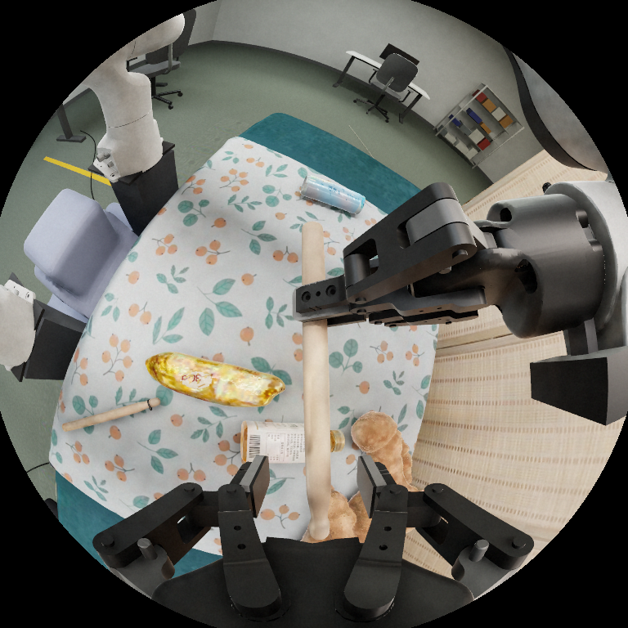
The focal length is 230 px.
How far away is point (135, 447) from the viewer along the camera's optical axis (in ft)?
0.80

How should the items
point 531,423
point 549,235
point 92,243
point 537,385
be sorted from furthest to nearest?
point 92,243, point 531,423, point 537,385, point 549,235

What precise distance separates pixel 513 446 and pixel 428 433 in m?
0.30

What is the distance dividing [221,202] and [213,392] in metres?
0.37

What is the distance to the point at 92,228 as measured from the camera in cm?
31.5

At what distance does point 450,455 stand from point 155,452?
695mm

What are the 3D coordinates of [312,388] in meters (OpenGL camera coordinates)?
(-0.001, -0.043, -0.128)

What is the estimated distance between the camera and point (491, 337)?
1.619ft

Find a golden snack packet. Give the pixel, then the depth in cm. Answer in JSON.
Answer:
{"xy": [174, 365], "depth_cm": 27.8}

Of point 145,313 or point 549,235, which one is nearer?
point 549,235

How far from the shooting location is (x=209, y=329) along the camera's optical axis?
1.136 ft

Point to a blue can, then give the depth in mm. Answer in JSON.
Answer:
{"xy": [319, 192], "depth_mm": 456}

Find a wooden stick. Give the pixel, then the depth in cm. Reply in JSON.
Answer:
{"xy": [317, 352], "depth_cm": 13.3}

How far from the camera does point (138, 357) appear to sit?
289 millimetres

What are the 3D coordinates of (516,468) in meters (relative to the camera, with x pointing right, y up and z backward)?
(0.455, -0.349, -0.274)

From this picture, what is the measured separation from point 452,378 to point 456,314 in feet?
2.04

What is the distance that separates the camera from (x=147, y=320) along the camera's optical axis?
0.31m

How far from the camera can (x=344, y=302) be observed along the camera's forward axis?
11.6cm

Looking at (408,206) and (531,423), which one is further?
(531,423)

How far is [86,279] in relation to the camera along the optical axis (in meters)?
0.36
